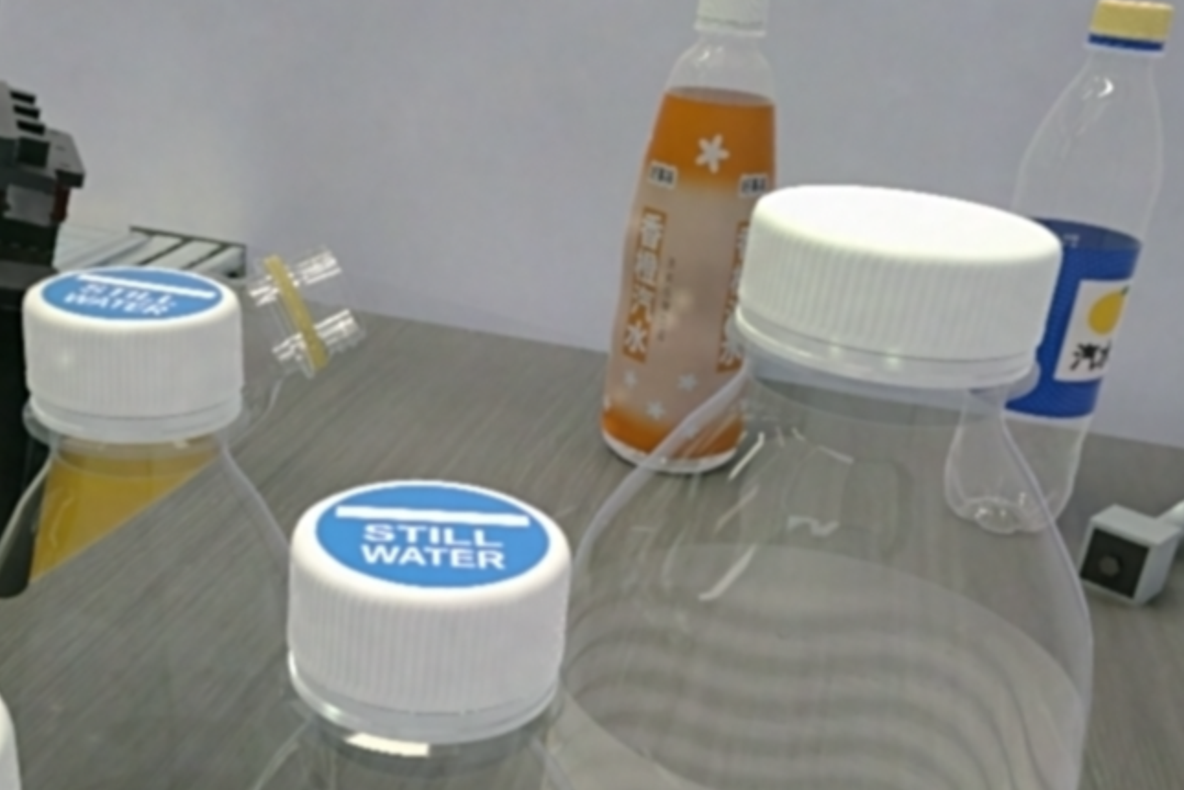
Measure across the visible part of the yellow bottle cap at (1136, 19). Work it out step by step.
Actual size: about 2.9 cm
Edges: (1094, 14), (1170, 23)
Size in pixels = sqrt((1170 - 1094)^2 + (23 - 14)^2) = 77 px
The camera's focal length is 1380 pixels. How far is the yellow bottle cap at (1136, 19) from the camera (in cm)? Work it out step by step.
Depth = focal length * actual size / size in pixels = 1380 * 2.9 / 77 = 52.0 cm
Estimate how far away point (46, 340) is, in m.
0.19
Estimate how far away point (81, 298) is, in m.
0.19
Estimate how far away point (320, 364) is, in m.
0.35
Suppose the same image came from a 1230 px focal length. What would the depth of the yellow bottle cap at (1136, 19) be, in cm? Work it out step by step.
Depth = focal length * actual size / size in pixels = 1230 * 2.9 / 77 = 46.3 cm
